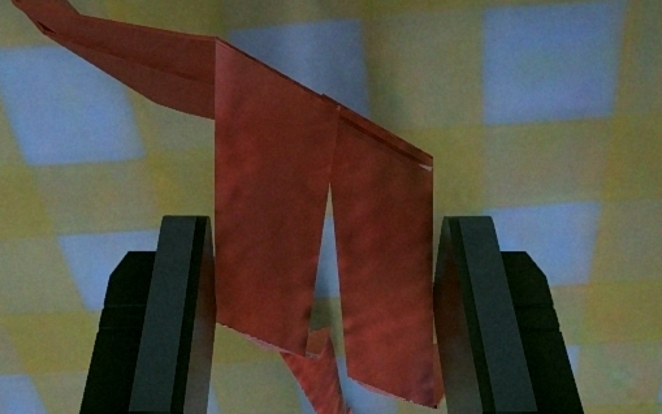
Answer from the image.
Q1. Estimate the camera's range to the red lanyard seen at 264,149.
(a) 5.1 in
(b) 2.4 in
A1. a

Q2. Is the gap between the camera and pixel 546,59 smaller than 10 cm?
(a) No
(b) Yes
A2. a

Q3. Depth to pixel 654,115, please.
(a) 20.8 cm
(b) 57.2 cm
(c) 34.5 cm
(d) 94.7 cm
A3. a

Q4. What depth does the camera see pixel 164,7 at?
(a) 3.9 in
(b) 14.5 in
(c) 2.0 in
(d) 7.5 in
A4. d

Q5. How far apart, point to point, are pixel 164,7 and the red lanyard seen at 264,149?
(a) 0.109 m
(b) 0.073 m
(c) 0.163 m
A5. b

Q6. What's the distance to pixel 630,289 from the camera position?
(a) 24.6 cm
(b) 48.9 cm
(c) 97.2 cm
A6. a

